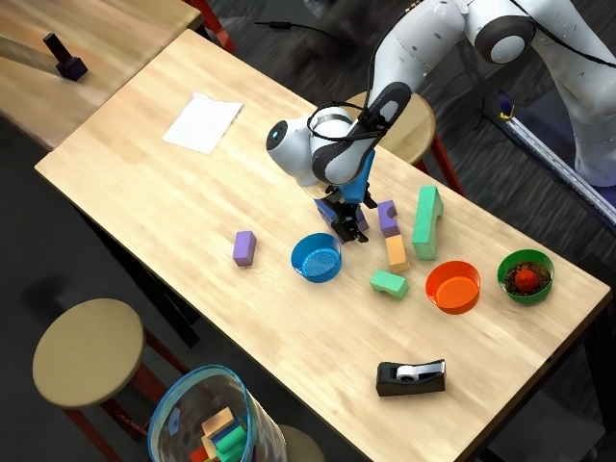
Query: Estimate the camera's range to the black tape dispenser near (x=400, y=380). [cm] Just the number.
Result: 230
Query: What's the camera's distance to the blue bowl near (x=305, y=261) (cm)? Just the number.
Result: 262
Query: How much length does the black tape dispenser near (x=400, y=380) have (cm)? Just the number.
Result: 15
